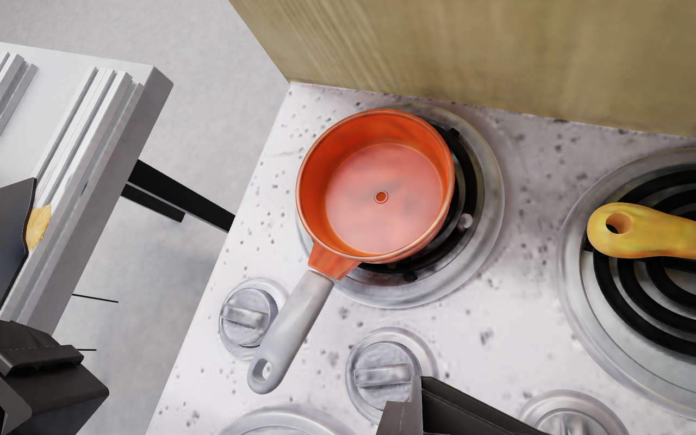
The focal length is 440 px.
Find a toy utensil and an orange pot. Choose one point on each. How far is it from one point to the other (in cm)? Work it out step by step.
Toy utensil: pixel (646, 228), depth ≈ 20.2 cm
Orange pot: pixel (369, 169), depth ≈ 27.2 cm
Difference across the image ≈ 12.9 cm
Depth difference = 27.2 - 20.2 = 7.0 cm
Distance = √(difference across the image² + depth difference²) = √(12.9² + 7.0²) = 14.7 cm
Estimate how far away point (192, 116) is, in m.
1.203
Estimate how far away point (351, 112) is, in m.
0.317
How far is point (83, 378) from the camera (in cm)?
16.5
